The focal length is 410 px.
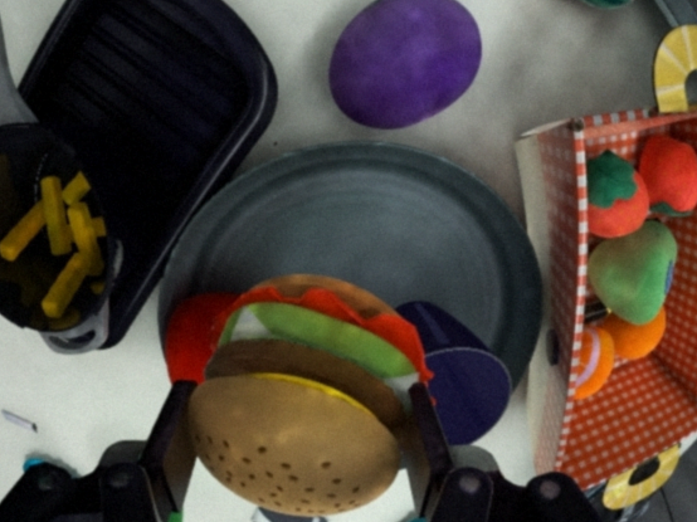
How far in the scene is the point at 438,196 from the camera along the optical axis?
0.250 metres

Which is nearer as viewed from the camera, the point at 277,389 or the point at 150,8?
the point at 277,389

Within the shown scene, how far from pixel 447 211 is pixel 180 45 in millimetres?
196

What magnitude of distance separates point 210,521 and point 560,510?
1.386 feet

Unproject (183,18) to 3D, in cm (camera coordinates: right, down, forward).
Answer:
(-8.9, -13.3, 18.5)

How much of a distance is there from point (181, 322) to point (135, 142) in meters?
0.118

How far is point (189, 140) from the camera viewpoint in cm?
23.0

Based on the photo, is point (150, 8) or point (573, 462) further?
point (573, 462)

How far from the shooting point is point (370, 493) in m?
0.101

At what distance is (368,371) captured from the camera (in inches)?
4.33

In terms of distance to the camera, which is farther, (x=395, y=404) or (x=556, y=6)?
(x=556, y=6)

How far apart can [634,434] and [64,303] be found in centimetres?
41.9

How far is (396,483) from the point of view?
355mm

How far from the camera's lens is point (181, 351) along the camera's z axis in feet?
0.676

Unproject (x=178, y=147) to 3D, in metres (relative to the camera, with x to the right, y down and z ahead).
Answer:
(-0.105, -0.070, 0.232)

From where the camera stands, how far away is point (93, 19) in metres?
0.191

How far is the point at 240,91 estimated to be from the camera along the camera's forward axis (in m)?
0.224
